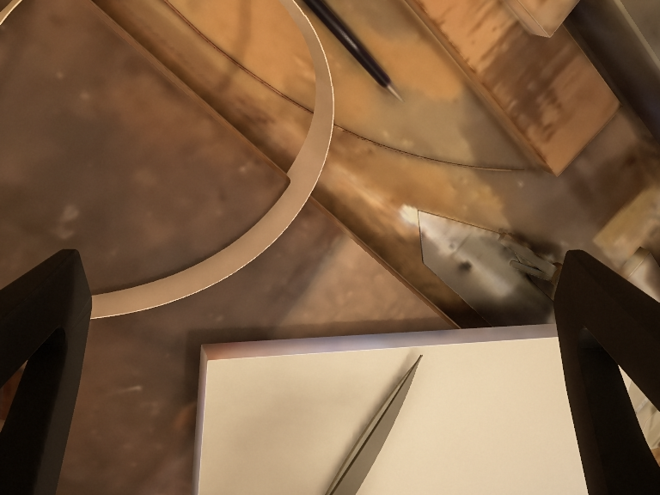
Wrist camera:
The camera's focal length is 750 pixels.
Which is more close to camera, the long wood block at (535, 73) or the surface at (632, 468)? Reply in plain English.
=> Of the two, the long wood block at (535, 73) and the surface at (632, 468), the one nearest the camera is the surface at (632, 468).
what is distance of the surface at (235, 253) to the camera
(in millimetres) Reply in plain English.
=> The range from the camera to the surface at (235, 253) is 392 millimetres.
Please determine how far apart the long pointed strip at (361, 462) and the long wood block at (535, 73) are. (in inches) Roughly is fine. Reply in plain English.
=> The actual distance between the long pointed strip at (361, 462) and the long wood block at (535, 73) is close to 10 inches.
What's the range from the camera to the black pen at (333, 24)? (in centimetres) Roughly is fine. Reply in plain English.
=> Looking through the camera, the black pen at (333, 24) is about 42 centimetres away.
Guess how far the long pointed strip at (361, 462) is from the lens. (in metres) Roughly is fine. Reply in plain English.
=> The long pointed strip at (361, 462) appears at a camera distance of 0.45 metres.
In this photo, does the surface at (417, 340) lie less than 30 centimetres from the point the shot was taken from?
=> no
